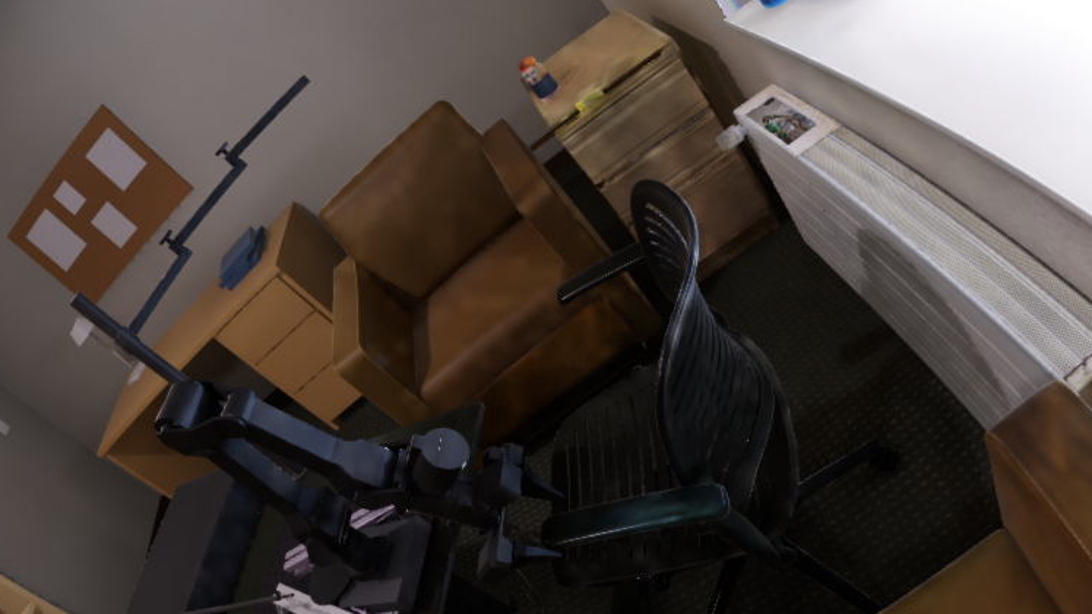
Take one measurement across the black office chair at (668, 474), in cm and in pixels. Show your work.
Actual size ≈ 52.6 cm
Opposite edges: (551, 574), (779, 380)
Apparent size = √((779 − 551)² + (574 − 380)²) = 299 px
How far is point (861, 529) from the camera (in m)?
1.41
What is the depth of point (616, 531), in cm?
87.6
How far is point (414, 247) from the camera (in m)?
2.28
